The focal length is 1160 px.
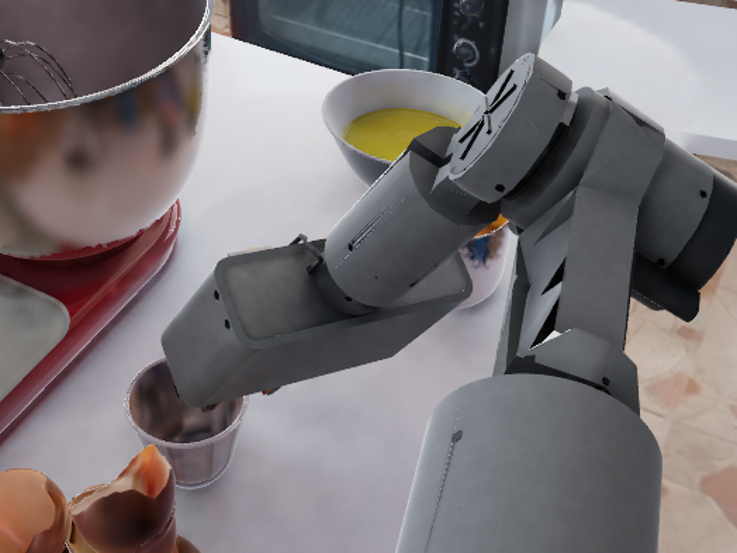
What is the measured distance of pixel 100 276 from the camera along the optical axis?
0.787m

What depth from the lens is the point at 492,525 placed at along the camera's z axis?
0.970 feet

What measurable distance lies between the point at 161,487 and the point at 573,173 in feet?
0.768

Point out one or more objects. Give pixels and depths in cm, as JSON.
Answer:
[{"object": "broken brown eggshell", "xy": [139, 486], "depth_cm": 52.5}]

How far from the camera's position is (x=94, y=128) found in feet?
2.168

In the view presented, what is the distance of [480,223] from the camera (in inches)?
18.61

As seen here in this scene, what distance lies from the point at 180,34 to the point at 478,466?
568 mm

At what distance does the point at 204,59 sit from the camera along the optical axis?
719mm

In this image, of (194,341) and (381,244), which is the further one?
(194,341)

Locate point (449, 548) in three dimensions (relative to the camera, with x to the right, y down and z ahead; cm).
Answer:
(2.0, 6.9, 29.6)

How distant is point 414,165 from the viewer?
0.470 m

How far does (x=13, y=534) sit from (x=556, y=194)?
0.292 m

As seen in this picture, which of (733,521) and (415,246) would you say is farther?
(733,521)

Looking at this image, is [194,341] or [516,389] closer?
[516,389]

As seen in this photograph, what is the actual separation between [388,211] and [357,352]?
141mm

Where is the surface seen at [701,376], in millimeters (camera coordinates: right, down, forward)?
(521, 156, 1839)

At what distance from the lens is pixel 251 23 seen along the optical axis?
237.3 centimetres

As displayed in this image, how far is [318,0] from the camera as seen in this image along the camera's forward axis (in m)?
2.262
